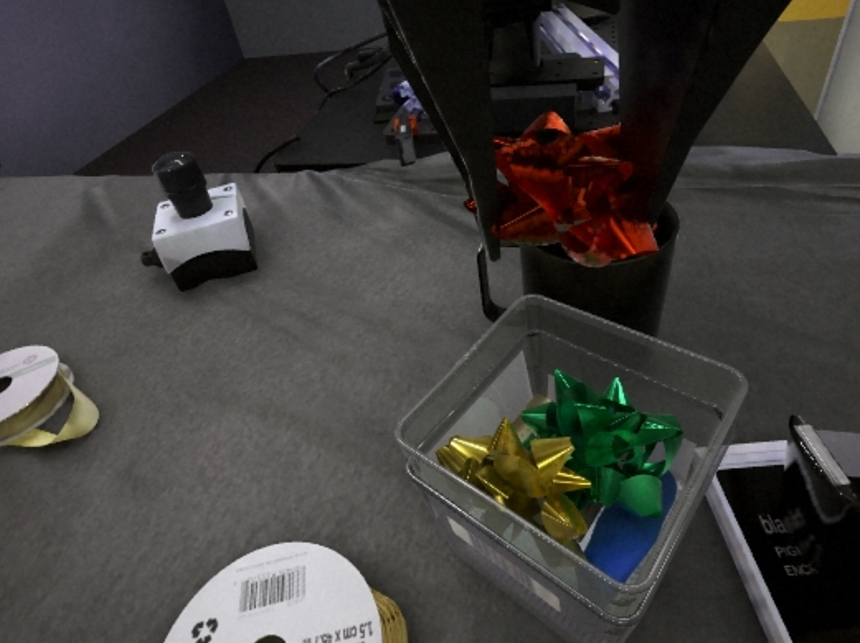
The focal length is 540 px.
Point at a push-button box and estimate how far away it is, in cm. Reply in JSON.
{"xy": [213, 241], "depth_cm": 46.2}
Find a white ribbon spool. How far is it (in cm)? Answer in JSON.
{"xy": [15, 413], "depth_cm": 36.5}
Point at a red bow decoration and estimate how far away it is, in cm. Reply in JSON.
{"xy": [578, 182], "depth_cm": 15.3}
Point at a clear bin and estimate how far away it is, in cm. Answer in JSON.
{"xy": [608, 633], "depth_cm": 18.0}
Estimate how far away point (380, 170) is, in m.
0.60
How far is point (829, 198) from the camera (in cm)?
43.9
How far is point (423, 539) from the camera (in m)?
0.28
